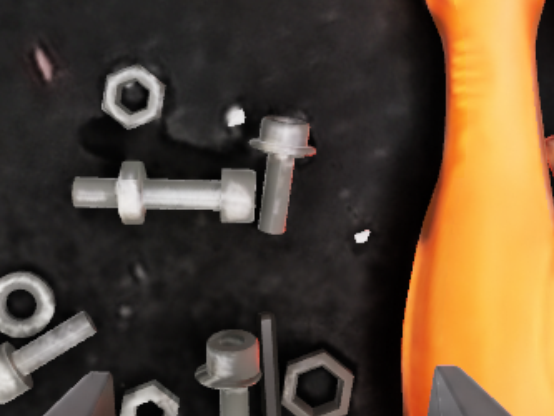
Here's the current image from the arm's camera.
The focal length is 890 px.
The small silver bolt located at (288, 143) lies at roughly 158 mm from the camera.
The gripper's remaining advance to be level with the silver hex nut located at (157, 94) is 62 mm.
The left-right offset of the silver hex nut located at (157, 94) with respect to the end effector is 21 mm to the left.
